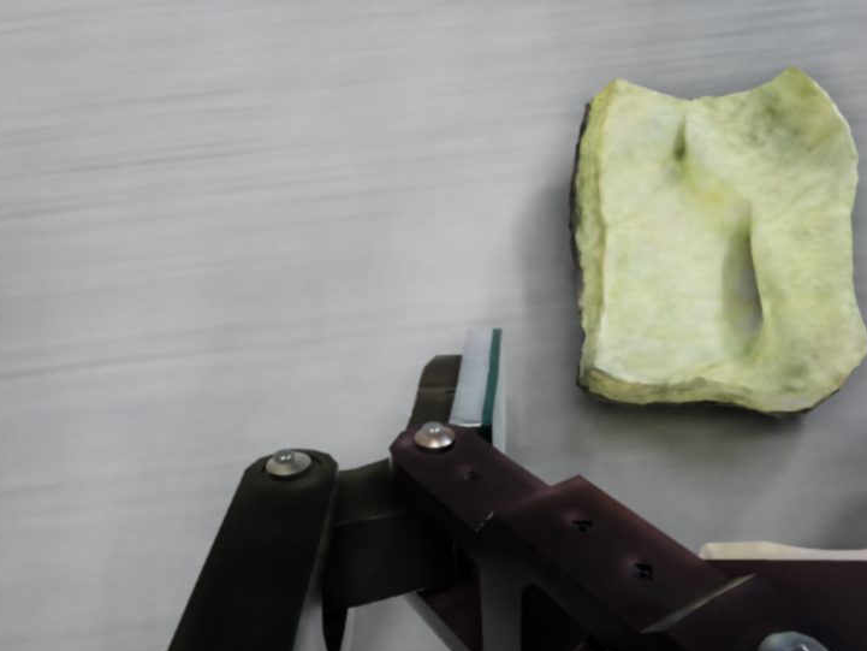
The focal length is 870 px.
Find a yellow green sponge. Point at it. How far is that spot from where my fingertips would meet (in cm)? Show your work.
Where the fingertips would meet: at (714, 351), depth ~ 17.0 cm
Yellow green sponge: at (695, 293), depth ~ 16.4 cm
Forward = object depth - fingertip depth = 16.4 - 17.0 = -0.6 cm
Right of the fingertips ~ -0.5 cm
Down from the fingertips ~ -1.1 cm
Distance = sqrt(forward**2 + right**2 + down**2) = sqrt((-0.6)**2 + (-0.5)**2 + (-1.1)**2) = 1.3 cm
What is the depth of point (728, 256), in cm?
16.8
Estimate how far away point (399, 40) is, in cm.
19.8
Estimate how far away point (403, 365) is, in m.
0.177
